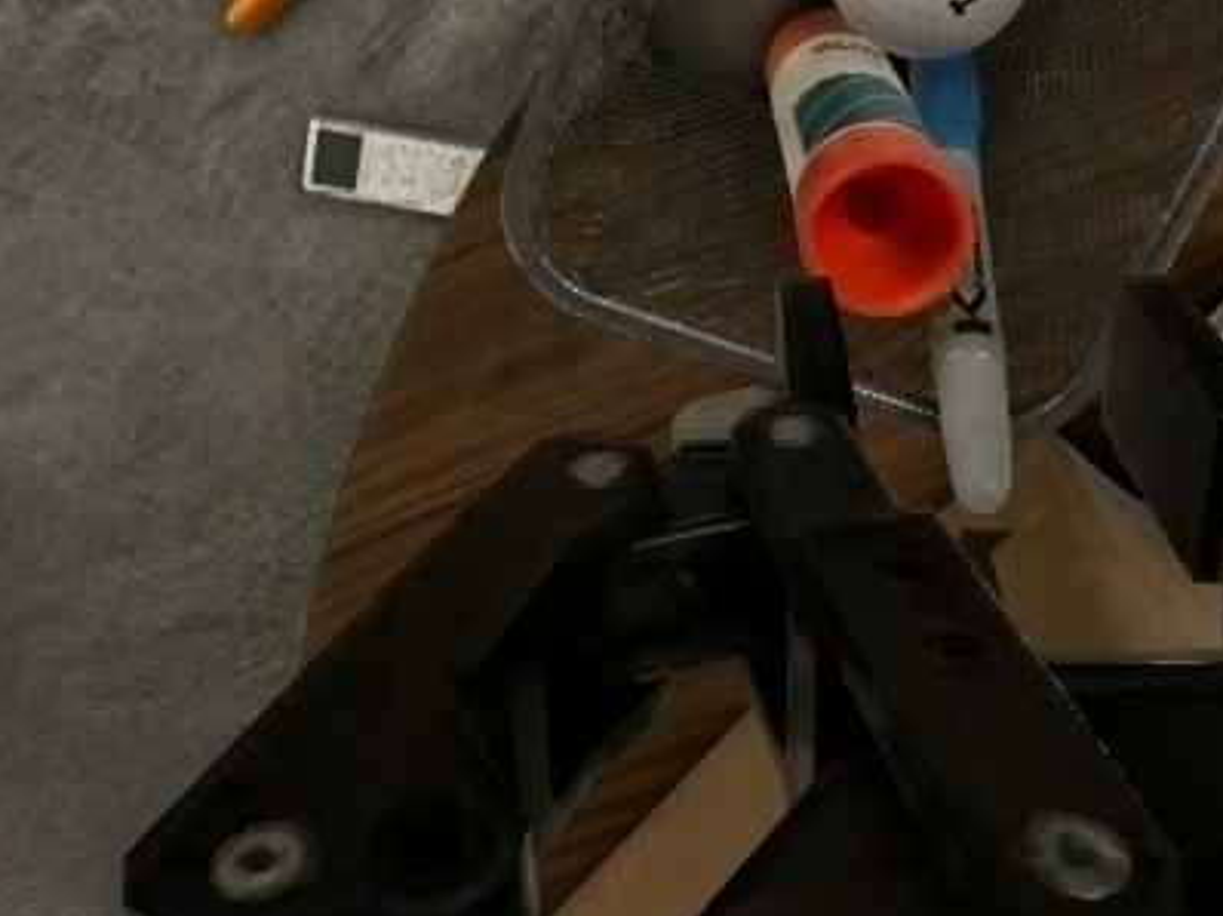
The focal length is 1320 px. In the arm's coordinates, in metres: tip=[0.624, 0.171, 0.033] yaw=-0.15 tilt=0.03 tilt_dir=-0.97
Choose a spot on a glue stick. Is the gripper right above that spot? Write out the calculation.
Glue stick: at (849, 146)
Where the gripper would land: (906, 204)
Offset right in the picture ≈ -0.010 m
Offset up in the picture ≈ 0.013 m
Picture right, in the arm's axes = (cos(yaw), sin(yaw)) = (cos(-0.15), sin(-0.15)) = (0.989, -0.149)
Picture up, in the arm's axes = (-sin(yaw), cos(yaw)) = (0.149, 0.989)
Move = offset right * picture right + offset up * picture up = -0.010 * (0.989, -0.149) + 0.013 * (0.149, 0.989) = (-0.008, 0.014) m
New position = tip + move = (0.624, 0.171) + (-0.008, 0.014) = (0.616, 0.185) m
Distance to move = sqrt((-0.008)^2 + 0.014^2) = 0.016 m
Lined up (within 0.02 m)? 0.016 < 0.02, so yes
